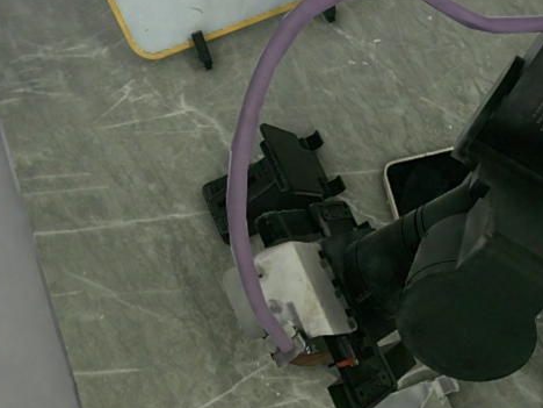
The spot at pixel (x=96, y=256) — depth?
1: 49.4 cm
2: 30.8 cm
1
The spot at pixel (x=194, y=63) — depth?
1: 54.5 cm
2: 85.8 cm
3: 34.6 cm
1
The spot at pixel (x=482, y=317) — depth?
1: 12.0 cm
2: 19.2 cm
2
